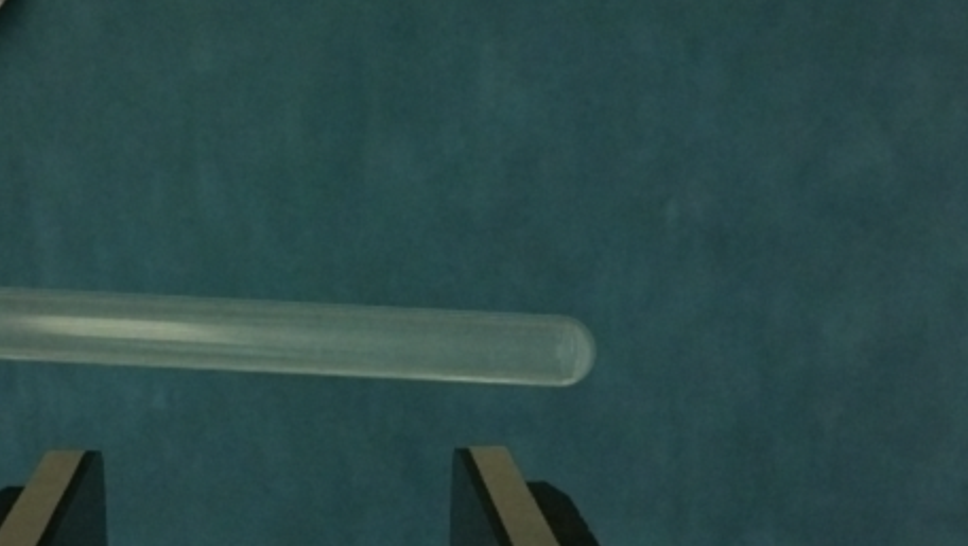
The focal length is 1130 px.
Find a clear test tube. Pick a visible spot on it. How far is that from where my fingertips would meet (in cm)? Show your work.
Where the fingertips would meet: at (278, 526), depth ~ 15.3 cm
Clear test tube: at (446, 349), depth ~ 32.2 cm
Ahead = object depth - fingertip depth = 32.2 - 15.3 = 16.9 cm
Right of the fingertips ~ 4.0 cm
Down from the fingertips ~ -1.4 cm
Distance = sqrt(ahead**2 + right**2 + down**2) = sqrt(16.9**2 + 4.0**2 + (-1.4)**2) = 17.4 cm
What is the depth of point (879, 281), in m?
0.344
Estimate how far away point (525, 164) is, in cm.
33.3
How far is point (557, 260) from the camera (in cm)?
34.0
